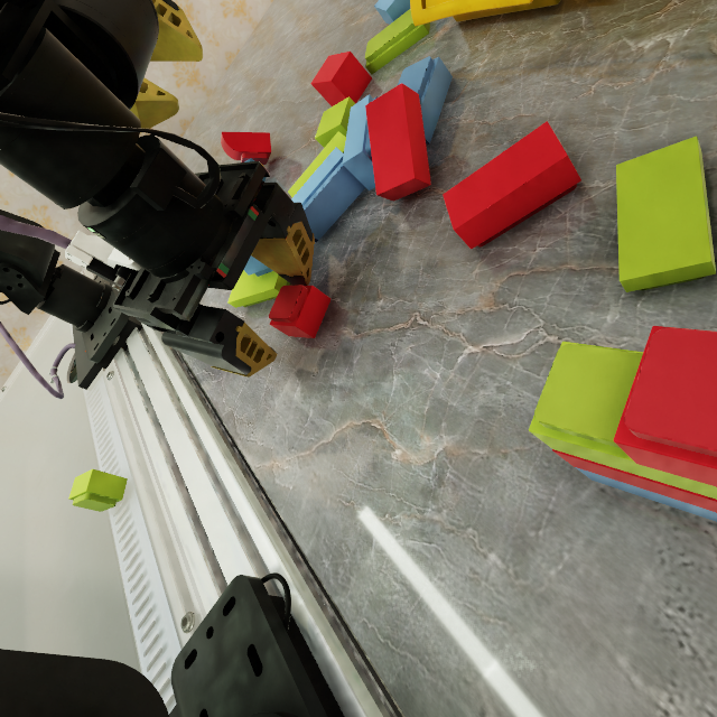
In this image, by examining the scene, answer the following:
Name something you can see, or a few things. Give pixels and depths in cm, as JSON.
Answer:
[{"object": "long blue toy brick", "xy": [337, 195], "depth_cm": 38.5}, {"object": "small red toy brick", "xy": [305, 301], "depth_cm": 34.5}, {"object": "wide red toy brick", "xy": [529, 177], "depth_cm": 25.1}]

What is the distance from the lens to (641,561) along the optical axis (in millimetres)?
174

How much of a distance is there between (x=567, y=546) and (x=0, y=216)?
343mm

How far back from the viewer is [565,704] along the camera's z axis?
0.17 metres

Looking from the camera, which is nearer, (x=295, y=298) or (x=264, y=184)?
(x=264, y=184)

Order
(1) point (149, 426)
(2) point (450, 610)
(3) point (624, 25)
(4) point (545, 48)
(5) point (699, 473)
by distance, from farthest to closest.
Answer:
(1) point (149, 426) > (4) point (545, 48) > (3) point (624, 25) > (2) point (450, 610) > (5) point (699, 473)

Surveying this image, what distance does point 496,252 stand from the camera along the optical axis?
0.28 m

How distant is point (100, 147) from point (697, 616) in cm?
28.3

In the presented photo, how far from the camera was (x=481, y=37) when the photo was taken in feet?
1.24

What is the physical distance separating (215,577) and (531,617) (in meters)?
0.21

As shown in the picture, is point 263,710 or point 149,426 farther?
point 149,426

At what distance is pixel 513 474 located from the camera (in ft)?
0.71

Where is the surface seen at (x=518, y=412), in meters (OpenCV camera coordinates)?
(0.072, 0.024, 0.228)

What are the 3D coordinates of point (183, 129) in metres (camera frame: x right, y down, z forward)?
(-0.314, -0.410, 0.911)

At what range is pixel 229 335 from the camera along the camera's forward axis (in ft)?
0.94

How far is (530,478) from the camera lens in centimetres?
21.2

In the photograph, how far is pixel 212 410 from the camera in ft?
1.46

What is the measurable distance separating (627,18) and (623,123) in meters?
0.08
